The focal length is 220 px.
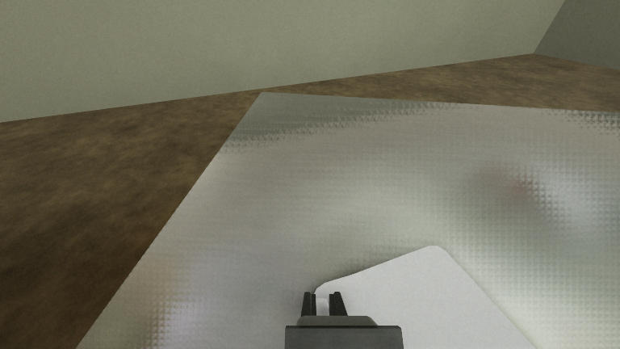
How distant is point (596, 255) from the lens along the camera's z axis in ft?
0.60

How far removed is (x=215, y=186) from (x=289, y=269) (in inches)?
5.24

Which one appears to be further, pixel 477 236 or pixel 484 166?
pixel 484 166

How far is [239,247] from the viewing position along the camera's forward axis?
0.19m

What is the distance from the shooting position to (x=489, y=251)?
0.614ft

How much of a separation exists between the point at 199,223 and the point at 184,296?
0.218ft

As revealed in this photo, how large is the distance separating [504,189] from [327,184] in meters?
0.20

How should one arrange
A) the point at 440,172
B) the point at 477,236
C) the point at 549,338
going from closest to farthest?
the point at 549,338, the point at 477,236, the point at 440,172

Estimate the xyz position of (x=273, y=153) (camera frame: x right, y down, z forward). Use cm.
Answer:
(-5.0, -2.8, 29.6)

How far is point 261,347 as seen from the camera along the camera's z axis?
137mm

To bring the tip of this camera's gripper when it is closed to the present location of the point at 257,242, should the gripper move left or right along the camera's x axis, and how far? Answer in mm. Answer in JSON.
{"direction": "left", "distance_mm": 54}

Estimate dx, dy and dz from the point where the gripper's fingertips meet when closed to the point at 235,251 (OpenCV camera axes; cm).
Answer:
(-7.2, -2.0, 4.9)

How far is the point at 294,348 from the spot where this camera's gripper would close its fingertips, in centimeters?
10.1

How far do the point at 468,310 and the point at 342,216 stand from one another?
0.11m

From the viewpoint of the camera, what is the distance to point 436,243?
193 millimetres

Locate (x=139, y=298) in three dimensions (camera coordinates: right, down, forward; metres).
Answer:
(-0.125, 0.090, 0.158)

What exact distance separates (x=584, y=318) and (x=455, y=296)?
0.279ft

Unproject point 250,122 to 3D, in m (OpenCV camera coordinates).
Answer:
(-0.100, -0.088, 0.365)

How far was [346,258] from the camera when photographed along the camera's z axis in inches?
7.15

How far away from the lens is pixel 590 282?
168mm

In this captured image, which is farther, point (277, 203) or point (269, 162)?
point (269, 162)

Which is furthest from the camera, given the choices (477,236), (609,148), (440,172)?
(609,148)

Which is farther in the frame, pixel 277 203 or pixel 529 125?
pixel 529 125

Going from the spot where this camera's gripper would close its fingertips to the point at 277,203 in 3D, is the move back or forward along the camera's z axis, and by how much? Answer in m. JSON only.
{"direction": "forward", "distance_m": 0.090}

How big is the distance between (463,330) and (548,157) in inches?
11.53

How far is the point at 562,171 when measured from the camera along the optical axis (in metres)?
0.27

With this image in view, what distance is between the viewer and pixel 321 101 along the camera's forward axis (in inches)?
17.07
